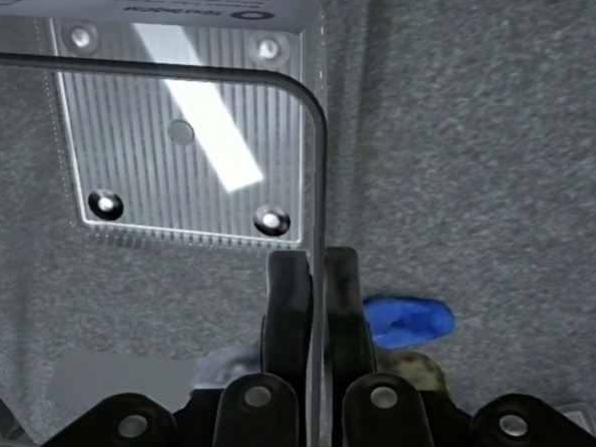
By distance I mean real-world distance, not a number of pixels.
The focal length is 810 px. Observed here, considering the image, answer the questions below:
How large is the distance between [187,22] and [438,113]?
20.6cm

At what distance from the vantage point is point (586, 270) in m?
0.38

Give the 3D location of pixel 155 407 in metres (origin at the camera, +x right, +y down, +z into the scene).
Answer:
(-0.021, 0.027, 0.120)

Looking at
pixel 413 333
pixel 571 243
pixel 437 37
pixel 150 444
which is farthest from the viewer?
pixel 413 333

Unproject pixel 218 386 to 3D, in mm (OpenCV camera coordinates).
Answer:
(-13, 27, 132)

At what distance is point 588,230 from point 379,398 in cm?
27.6

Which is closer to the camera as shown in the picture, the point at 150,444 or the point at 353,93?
the point at 150,444

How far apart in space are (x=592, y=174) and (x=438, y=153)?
67 millimetres

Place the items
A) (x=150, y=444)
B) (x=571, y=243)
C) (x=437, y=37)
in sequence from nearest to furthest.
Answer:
(x=150, y=444) < (x=437, y=37) < (x=571, y=243)

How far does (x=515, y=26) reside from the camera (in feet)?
1.07

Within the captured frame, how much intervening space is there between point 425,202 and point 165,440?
0.28 meters

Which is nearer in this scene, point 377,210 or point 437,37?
point 437,37

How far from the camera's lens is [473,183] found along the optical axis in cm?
36.9

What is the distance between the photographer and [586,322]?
0.40 m

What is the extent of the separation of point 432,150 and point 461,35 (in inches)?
2.12

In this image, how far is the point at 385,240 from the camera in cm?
39.4

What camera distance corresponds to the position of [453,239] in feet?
1.27

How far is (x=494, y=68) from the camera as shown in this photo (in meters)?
0.34

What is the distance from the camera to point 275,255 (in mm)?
158

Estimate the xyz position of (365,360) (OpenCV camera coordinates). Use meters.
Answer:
(0.011, 0.022, 0.132)

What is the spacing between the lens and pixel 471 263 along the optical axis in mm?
392

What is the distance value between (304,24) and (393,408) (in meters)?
0.09

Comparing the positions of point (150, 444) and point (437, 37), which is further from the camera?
point (437, 37)
